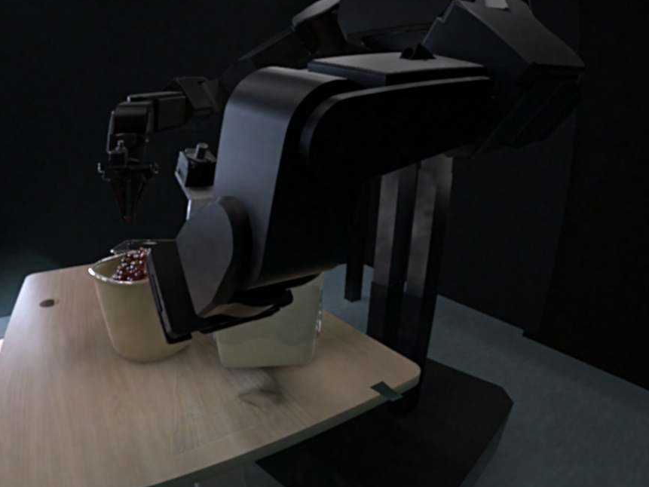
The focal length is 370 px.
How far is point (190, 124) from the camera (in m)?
0.73
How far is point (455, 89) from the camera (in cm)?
18.8
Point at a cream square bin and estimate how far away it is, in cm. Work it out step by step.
Position in the image: (275, 356)
Edges: (219, 354), (313, 349)
Size in pixels = √((313 − 219)² + (354 − 349)²) = 94 px
Physical size ≈ 13.2 cm
Depth = focal length × physical size ÷ size in pixels = 370 × 13.2 ÷ 94 = 52.0 cm
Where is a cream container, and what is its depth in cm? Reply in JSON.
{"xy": [108, 265], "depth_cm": 48.6}
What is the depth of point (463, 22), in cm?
20.8
